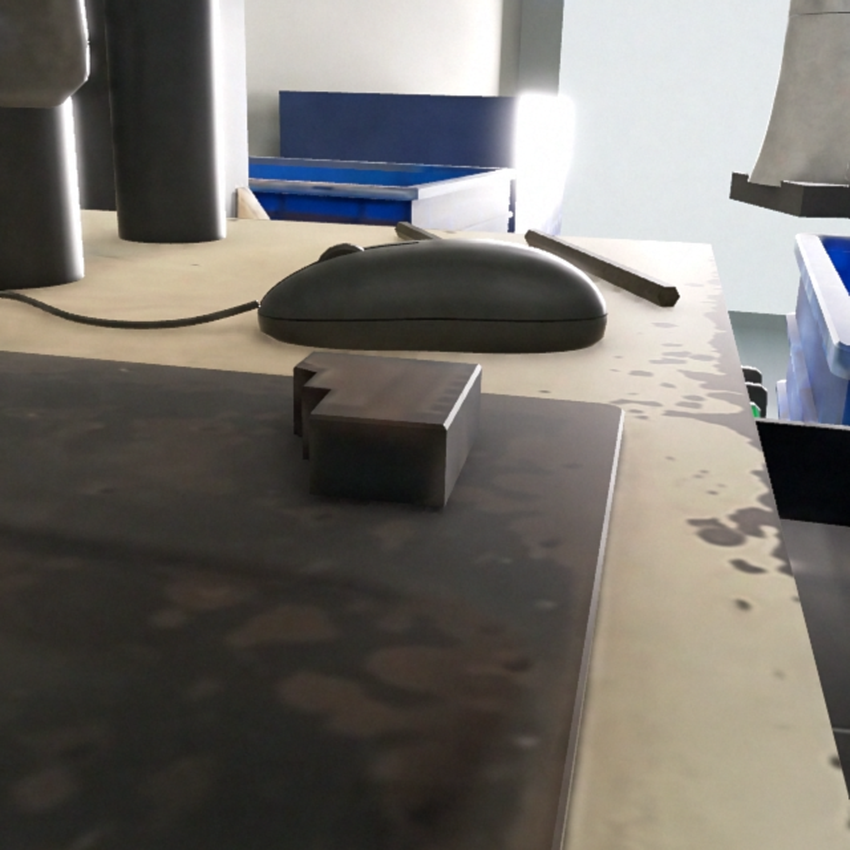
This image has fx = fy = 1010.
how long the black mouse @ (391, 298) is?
Lengthwise, the black mouse @ (391, 298) comes in at around 113mm.
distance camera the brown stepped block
From where the picture was taken, the brown stepped block is about 187mm away.
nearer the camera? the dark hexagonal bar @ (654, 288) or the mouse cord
Out of the dark hexagonal bar @ (654, 288) and the mouse cord, closest to the camera is the mouse cord.
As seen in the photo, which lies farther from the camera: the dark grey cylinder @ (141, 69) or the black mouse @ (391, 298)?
As for the dark grey cylinder @ (141, 69) and the black mouse @ (391, 298), the farther away is the dark grey cylinder.
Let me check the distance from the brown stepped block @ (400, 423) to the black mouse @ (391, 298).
The distance of the brown stepped block @ (400, 423) from the black mouse @ (391, 298) is about 148mm.
